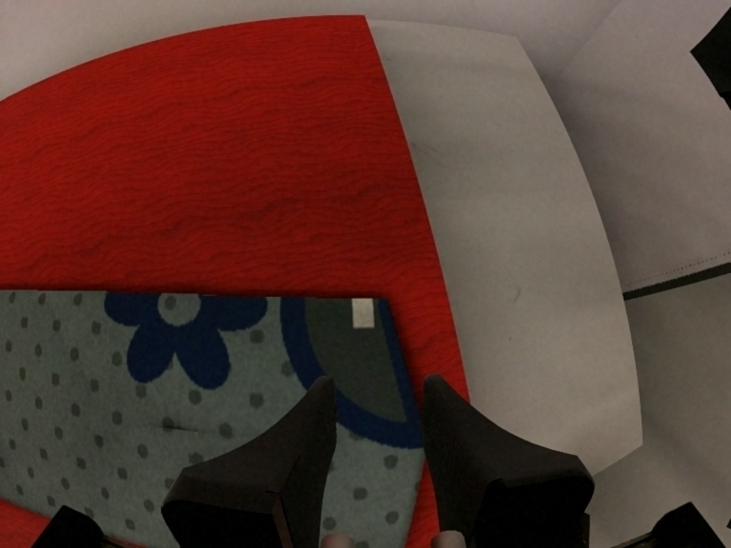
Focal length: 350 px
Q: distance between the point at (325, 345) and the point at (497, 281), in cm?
19.5 centimetres
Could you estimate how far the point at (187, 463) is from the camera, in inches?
6.3 inches
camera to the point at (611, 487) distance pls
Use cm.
57.1 centimetres
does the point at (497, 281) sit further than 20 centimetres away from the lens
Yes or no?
Yes
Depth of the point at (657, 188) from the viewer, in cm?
38.3 centimetres
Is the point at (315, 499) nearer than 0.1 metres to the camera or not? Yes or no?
Yes
